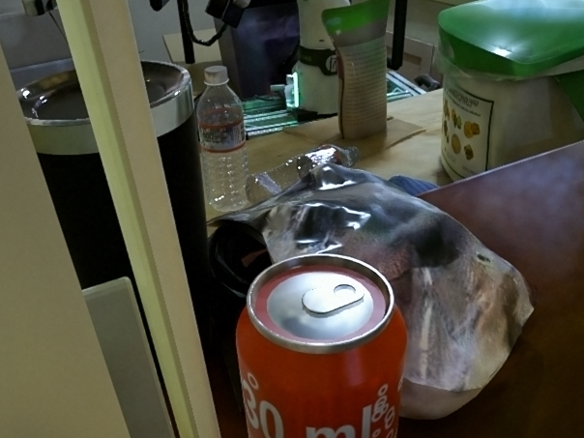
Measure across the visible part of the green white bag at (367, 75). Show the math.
Actual size ≈ 21.4 cm
Edges: (356, 3), (377, 134)
Size in pixels = √((377 - 356)² + (134 - 3)²) = 133 px
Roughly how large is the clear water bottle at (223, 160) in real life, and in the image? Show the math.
Actual size ≈ 17.5 cm
Edges: (217, 84), (228, 210)
Size in pixels = √((228 - 217)² + (210 - 84)²) = 126 px
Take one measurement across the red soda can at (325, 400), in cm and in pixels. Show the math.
Actual size ≈ 5.9 cm
Edges: (243, 400), (400, 400)
Size in pixels = 400 - 243 = 157 px
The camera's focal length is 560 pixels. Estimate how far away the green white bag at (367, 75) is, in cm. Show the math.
Depth = focal length × actual size / size in pixels = 560 × 21.4 / 133 = 90.1 cm
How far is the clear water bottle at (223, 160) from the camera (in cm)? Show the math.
Depth = focal length × actual size / size in pixels = 560 × 17.5 / 126 = 77.8 cm
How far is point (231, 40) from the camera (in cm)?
145.9
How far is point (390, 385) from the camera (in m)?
0.195
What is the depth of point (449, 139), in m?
0.803
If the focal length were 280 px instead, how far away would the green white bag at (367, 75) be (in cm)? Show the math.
Depth = focal length × actual size / size in pixels = 280 × 21.4 / 133 = 45.1 cm
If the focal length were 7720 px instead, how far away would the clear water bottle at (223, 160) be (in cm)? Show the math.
Depth = focal length × actual size / size in pixels = 7720 × 17.5 / 126 = 1072.2 cm
